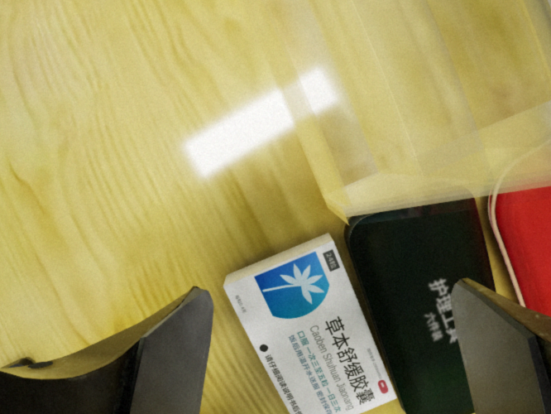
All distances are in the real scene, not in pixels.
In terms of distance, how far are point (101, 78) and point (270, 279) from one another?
0.569 feet

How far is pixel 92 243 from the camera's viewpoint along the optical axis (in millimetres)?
285

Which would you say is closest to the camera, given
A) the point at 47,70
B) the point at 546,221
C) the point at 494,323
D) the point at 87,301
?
the point at 494,323

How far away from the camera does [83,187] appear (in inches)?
10.97

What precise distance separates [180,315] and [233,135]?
0.567ft

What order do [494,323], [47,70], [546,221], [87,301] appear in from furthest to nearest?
[87,301]
[47,70]
[546,221]
[494,323]

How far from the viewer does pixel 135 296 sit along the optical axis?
0.953 feet

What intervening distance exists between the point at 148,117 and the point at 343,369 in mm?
212

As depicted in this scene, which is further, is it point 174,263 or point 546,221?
point 174,263

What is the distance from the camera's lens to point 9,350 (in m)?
0.298

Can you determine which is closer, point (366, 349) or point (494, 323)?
point (494, 323)

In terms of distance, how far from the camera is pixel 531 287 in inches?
10.08

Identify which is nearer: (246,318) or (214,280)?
(246,318)

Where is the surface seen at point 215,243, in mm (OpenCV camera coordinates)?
(-40, 24, 285)

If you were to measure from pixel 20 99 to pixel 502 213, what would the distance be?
33.9 cm

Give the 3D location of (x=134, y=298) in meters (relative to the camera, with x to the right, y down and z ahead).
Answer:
(-0.100, 0.063, 0.291)

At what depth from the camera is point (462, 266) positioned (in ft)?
0.845

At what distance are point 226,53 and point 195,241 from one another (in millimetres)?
124

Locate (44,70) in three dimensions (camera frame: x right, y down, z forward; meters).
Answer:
(-0.164, -0.095, 0.266)

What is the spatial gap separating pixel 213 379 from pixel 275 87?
210mm

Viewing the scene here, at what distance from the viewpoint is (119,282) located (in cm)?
28.9

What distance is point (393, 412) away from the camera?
308 millimetres

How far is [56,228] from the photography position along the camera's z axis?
0.283 m
